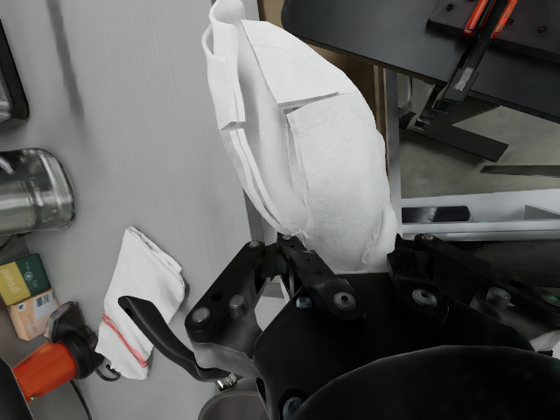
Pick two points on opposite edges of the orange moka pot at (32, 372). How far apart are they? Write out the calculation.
Physical span ≈ 9.1 cm
Opposite edges: (33, 351), (54, 388)
Span in the image = sqrt((54 - 33)^2 + (388 - 351)^2) = 43 px
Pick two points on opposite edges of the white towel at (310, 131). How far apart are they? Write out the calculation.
Physical span ≈ 6.9 cm
Opposite edges: (235, 167), (368, 105)
Span in the image = sqrt((368 - 235)^2 + (167 - 105)^2) = 147 px
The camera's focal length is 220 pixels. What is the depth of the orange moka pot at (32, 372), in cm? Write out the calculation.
Distance from the camera = focal length * physical span / span in the image = 220 * 9.1 / 43 = 46.6 cm
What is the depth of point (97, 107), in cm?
34.9
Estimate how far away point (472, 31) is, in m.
0.20
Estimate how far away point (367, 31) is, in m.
0.24
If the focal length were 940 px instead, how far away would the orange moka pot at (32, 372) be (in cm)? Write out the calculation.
Distance from the camera = focal length * physical span / span in the image = 940 * 9.1 / 43 = 198.9 cm
